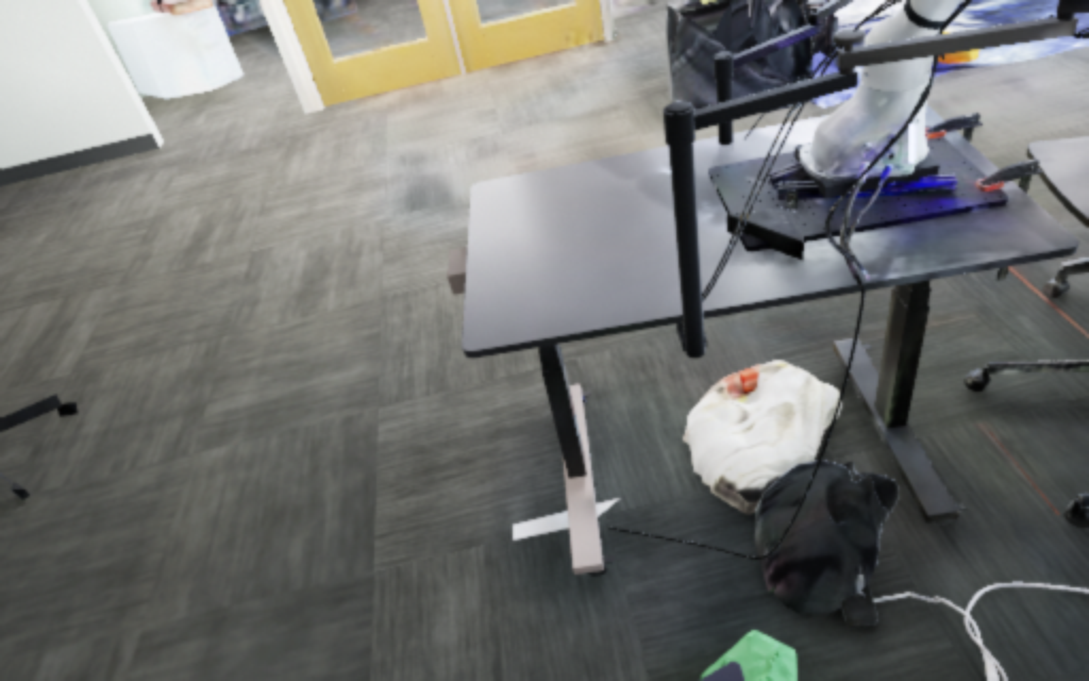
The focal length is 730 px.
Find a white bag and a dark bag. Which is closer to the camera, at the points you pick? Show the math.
White bag: at (794, 407), depth ≈ 190.0 cm
Dark bag: at (849, 528), depth ≈ 160.5 cm
Compare the depths: 160.5 < 190.0
Closer: dark bag
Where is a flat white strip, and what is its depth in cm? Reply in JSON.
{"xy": [532, 526], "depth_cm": 188.6}
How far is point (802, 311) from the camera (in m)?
2.313
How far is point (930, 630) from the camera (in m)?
1.513
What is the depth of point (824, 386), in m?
1.951
